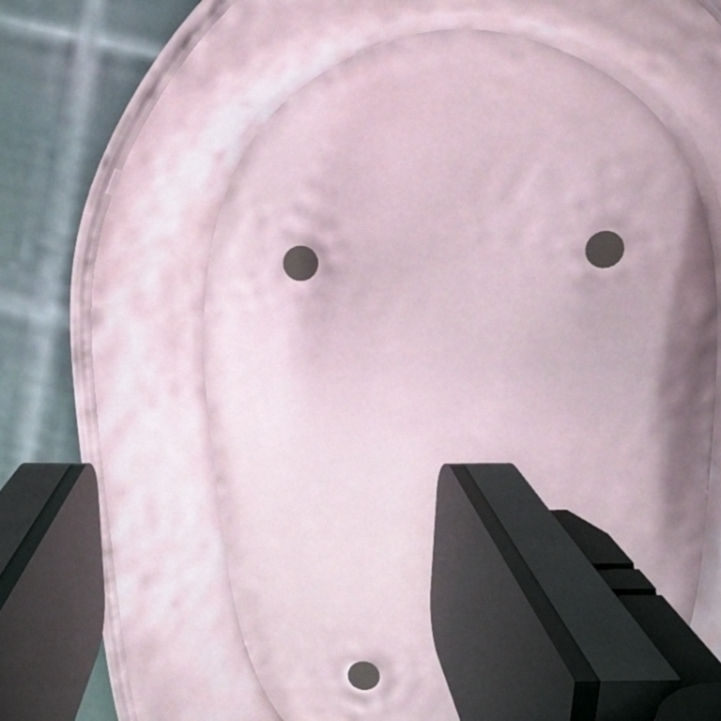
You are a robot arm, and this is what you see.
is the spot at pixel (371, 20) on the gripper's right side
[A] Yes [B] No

[A] Yes

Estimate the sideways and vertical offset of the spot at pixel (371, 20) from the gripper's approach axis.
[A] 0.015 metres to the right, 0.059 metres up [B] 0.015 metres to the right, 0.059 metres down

[A] 0.015 metres to the right, 0.059 metres up

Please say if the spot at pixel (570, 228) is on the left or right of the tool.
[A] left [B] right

[B] right

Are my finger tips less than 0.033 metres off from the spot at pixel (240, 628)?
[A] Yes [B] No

[B] No

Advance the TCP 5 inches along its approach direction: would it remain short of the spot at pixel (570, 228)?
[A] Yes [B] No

[B] No

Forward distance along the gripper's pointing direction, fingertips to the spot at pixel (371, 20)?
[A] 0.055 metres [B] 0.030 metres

[A] 0.055 metres

